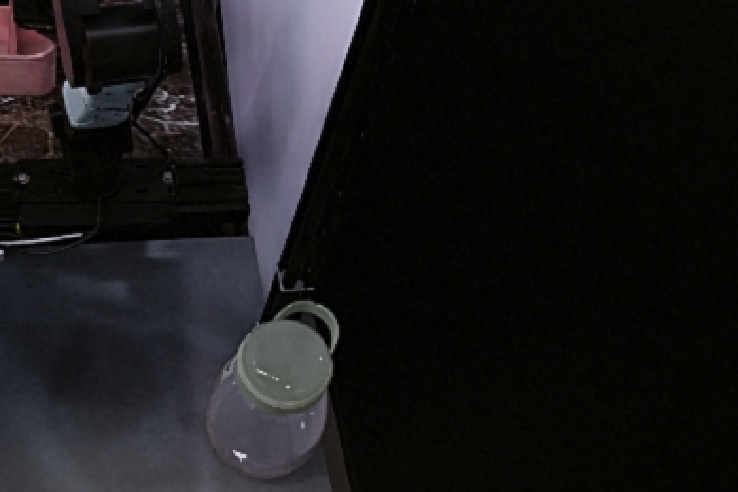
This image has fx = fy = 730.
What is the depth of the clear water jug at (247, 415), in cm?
73.0
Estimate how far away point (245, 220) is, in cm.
99.1
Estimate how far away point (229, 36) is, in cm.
114.5
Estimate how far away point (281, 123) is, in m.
0.792
